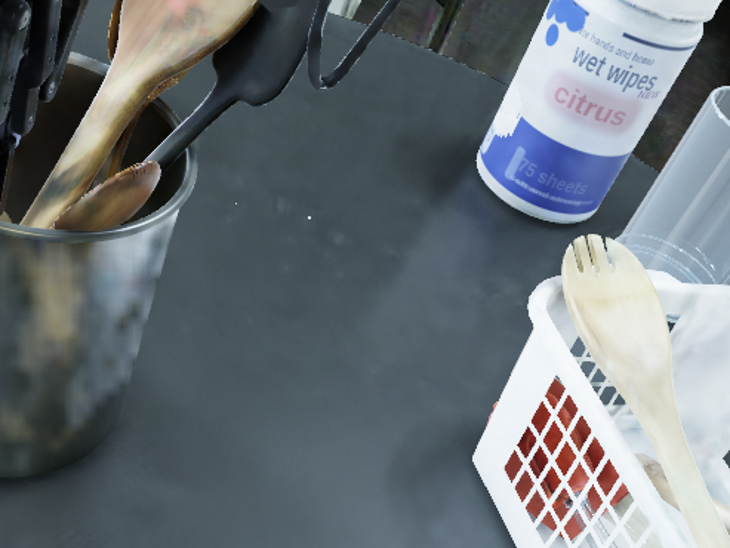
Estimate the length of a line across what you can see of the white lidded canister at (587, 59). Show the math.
True size ≈ 10.5 cm
Edges: (535, 32), (663, 99)
Apparent size = √((663 − 535)² + (99 − 32)²) = 144 px
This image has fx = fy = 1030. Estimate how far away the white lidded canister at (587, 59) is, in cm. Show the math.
Distance from the camera = focal length × true size / apparent size = 1030 × 10.5 / 144 = 75.1 cm
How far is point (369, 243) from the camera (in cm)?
72.9
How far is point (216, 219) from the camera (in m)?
0.698
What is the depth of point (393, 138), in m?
0.841
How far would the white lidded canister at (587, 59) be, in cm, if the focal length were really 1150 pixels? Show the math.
Distance from the camera = focal length × true size / apparent size = 1150 × 10.5 / 144 = 83.9 cm
